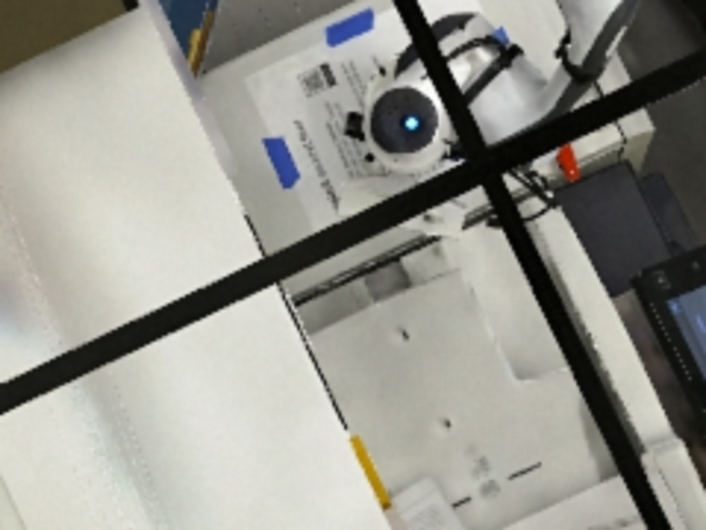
Q: I want to know how far the surface at (322,22) is from the camera. [meters] No need to be exact. Tell me briefly.
A: It's roughly 4.5 m from the lens.
Q: which one closer to camera, the surface at (113,131) or the surface at (669,290)? Tell me briefly.
A: The surface at (113,131) is closest.
Q: If you measured straight from the surface at (669,290) to the surface at (375,148) with a ruler, what would you get, in meters? No need to be exact. Tell me briefly.
A: Roughly 0.6 m in a straight line.
